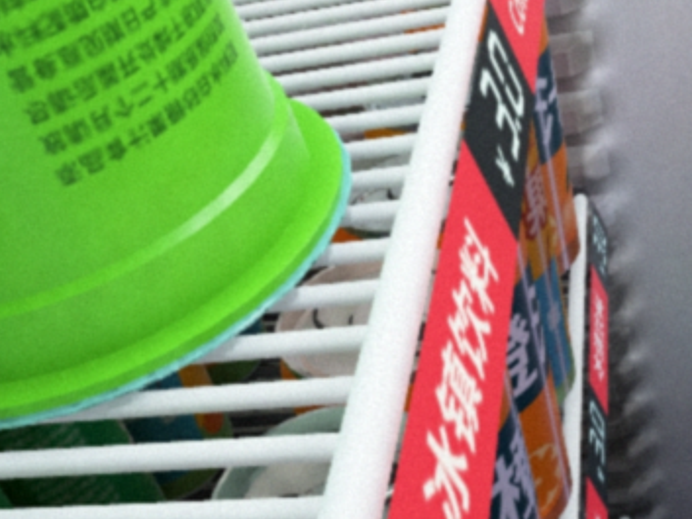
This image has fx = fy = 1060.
How far is the spot at pixel (x=114, y=94) from me, looking through this camera? Use cm. Roughly is fine. Leave out the unit.
Answer: 13
In this picture, how far from the camera is the spot at pixel (x=134, y=339)? Use cm. Roughly is fine. Leave out the unit.
Answer: 14
What's the camera depth reading for the spot at pixel (x=206, y=486)? Use cm. Roughly is fine. Leave out the unit.
Answer: 42
Need to know the nearer one: the spot at pixel (x=557, y=198) or the spot at pixel (x=291, y=138).
Answer: spot at pixel (x=291, y=138)
If you measured from the camera, would the spot at pixel (x=104, y=382) or the spot at pixel (x=375, y=175) be closer?
Answer: spot at pixel (x=104, y=382)
what's the real distance the spot at pixel (x=114, y=94) to the spot at pixel (x=206, y=486)
Use cm. Roughly is fine. Leave out the unit.
Answer: 31
